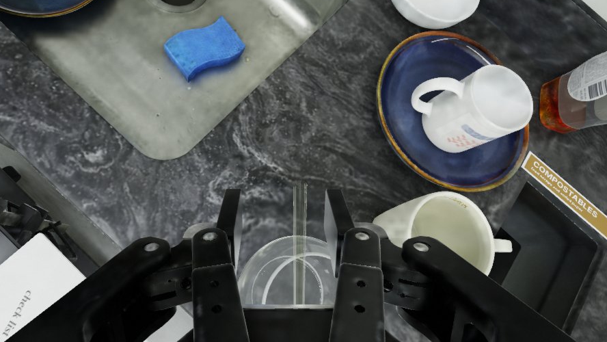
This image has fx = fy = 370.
<question>Work out how far the gripper fingertips are from the clear straw. A rough figure will do.</question>
<answer>approx. 10 cm</answer>
<question>The spot at pixel [46, 306] — how much sideways and how much up or down to line up? A rough figure will do.</question>
<answer>29 cm to the left, 26 cm down</answer>
<question>Report the horizontal and vertical correction that brings the gripper in line with the spot at pixel [382, 48]. A rough figure will do.</question>
<answer>15 cm to the right, 4 cm up</answer>
<question>Would you say the white mug at [508, 109] is less than 79 cm from the gripper's fingertips? Write 1 for yes and 0 for no.</question>
<answer>1</answer>
